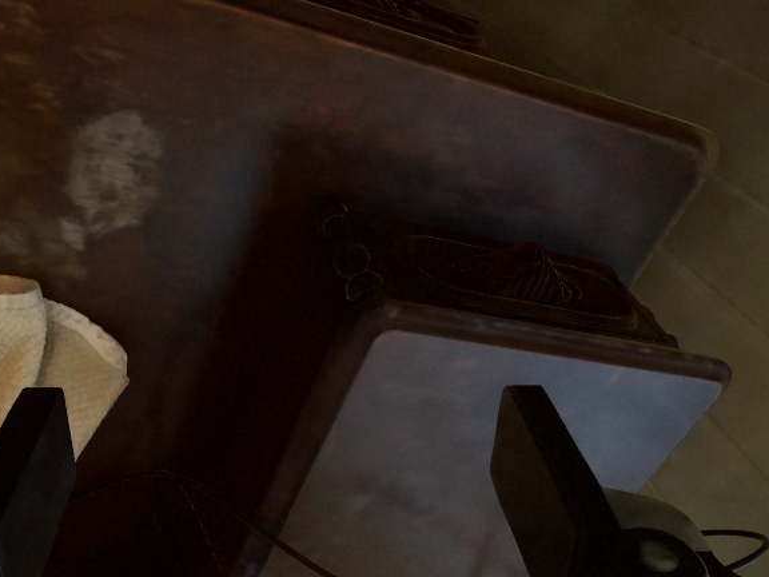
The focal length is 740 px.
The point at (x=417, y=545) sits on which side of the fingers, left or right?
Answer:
right
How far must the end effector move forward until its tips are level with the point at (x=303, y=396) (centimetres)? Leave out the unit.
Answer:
22.8
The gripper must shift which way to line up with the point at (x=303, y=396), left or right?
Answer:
right
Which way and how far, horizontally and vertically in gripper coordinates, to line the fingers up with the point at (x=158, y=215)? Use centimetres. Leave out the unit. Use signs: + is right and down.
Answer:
-7.1, 6.8
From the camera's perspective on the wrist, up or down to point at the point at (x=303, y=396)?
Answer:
down
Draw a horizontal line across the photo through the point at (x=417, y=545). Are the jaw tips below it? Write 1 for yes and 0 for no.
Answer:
0
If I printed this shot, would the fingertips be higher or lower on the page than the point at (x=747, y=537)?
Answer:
higher
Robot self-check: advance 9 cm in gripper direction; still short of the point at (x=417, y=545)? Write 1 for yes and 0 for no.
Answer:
1
